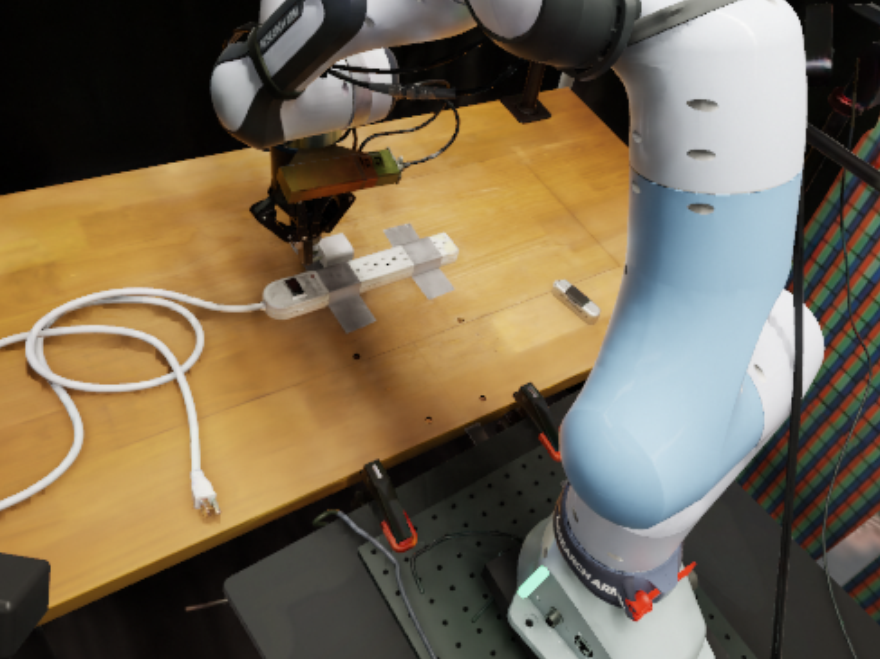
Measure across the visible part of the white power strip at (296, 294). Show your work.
Actual size: about 8.6 cm
Opposite edges: (262, 306), (325, 285)
Size in pixels = sqrt((325 - 262)^2 + (306 - 285)^2) = 66 px
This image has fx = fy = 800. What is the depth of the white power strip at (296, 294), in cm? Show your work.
Depth = focal length * actual size / size in pixels = 800 * 8.6 / 66 = 104.2 cm
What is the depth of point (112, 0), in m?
1.05
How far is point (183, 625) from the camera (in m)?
1.45
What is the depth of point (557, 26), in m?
0.44
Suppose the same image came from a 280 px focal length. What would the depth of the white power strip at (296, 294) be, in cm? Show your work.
Depth = focal length * actual size / size in pixels = 280 * 8.6 / 66 = 36.5 cm
